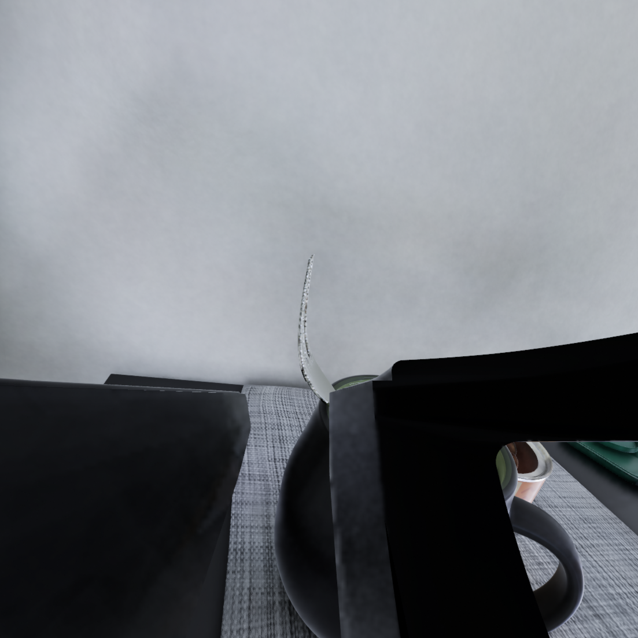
Hey, which is nearer the camera, the fork near (319,384) or the point at (217,520)? Answer: point at (217,520)
How far is the point at (244,497) from me, looking through this camera? Give it in centimetres. Answer: 22.2
depth from camera for the point at (124,375)
Give it in centimetres. Answer: 32.5
If I'm looking through this camera, how far away is the point at (59,483)? Give it in centimetres. Answer: 2.7
Estimate the distance from the camera to the point at (325,379). Give it in centimetres. Answer: 15.6
Tell me the distance between the fork near (319,384) and the point at (325,379). Give it in centimetres. Answer: 1.0
